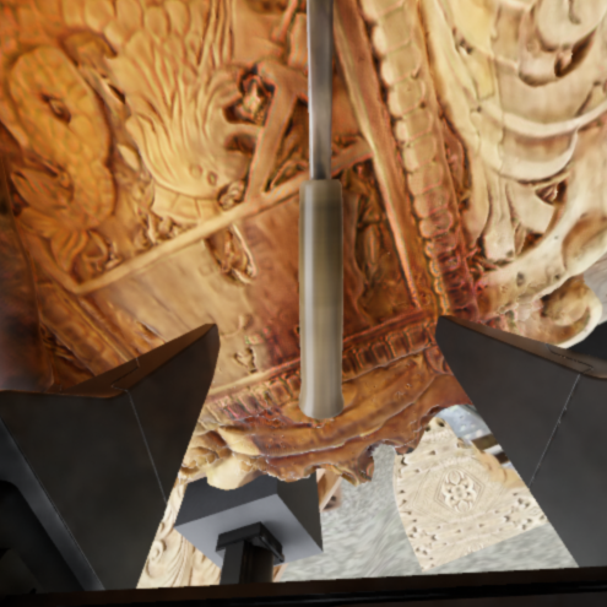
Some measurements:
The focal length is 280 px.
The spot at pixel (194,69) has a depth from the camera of 10.5 cm.
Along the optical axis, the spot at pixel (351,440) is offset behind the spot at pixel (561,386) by 12.9 cm.
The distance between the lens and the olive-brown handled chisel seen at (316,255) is 11.7 cm.
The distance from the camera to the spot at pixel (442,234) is 13.5 cm.
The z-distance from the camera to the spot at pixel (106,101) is 10.9 cm.
